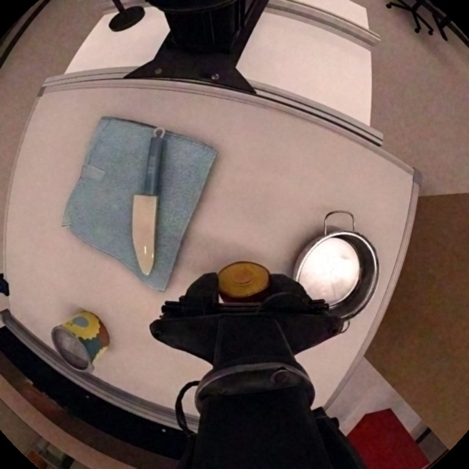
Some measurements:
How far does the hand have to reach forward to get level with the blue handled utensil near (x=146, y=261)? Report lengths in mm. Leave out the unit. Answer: 44
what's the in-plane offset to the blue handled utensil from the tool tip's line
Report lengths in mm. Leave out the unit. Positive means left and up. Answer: [98, 7]
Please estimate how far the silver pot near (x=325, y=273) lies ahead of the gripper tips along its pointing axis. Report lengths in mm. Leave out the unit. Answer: 52
